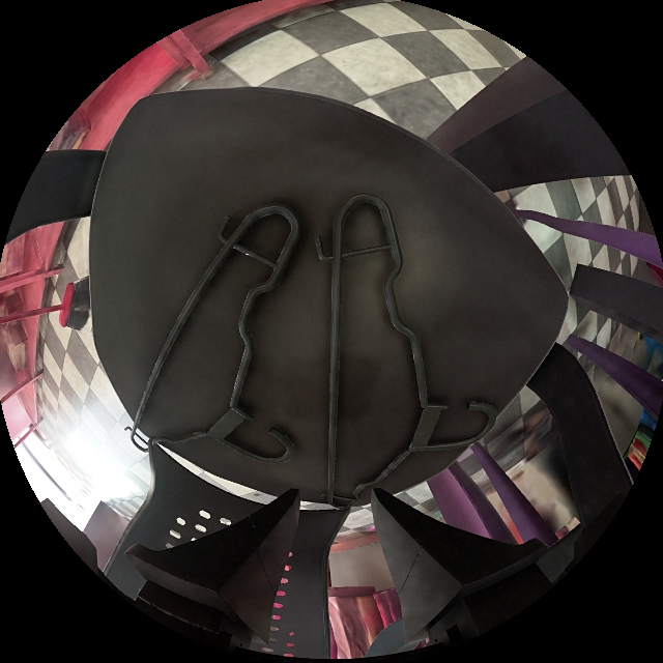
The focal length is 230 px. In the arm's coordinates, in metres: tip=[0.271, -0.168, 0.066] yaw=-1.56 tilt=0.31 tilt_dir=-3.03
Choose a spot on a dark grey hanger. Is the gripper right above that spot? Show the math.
Dark grey hanger: pixel (232, 243)
Spot straight below the gripper: (330, 389)
Error right in the picture ≈ -0.060 m
Error up in the picture ≈ 0.110 m
Picture right, in the arm's axes = (cos(yaw), sin(yaw)) = (cos(-1.56), sin(-1.56)) = (0.011, -1.000)
Picture up, in the arm's axes = (-sin(yaw), cos(yaw)) = (1.000, 0.011)
Move = error right × picture right + error up × picture up = -0.060 × (0.011, -1.000) + 0.110 × (1.000, 0.011) = (0.109, 0.061) m
New position = tip + move = (0.271, -0.168) + (0.109, 0.061) = (0.380, -0.107) m
Distance to move = √(0.109² + 0.061²) = 0.125 m
Lined up (within 0.02 m)? 0.125 ≥ 0.02, so no
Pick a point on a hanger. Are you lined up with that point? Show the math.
Hanger: pixel (422, 438)
Spot straight below the gripper: (330, 389)
Error right in the picture ≈ 0.086 m
Error up in the picture ≈ -0.057 m
Picture right, in the arm's axes = (cos(yaw), sin(yaw)) = (cos(-1.56), sin(-1.56)) = (0.011, -1.000)
Picture up, in the arm's axes = (-sin(yaw), cos(yaw)) = (1.000, 0.011)
Move = error right × picture right + error up × picture up = 0.086 × (0.011, -1.000) + (-0.057) × (1.000, 0.011) = (-0.056, -0.087) m
New position = tip + move = (0.271, -0.168) + (-0.056, -0.087) = (0.215, -0.255) m
Distance to move = √((-0.056)² + (-0.087)²) = 0.103 m
Lined up (within 0.02 m)? 0.103 ≥ 0.02, so no
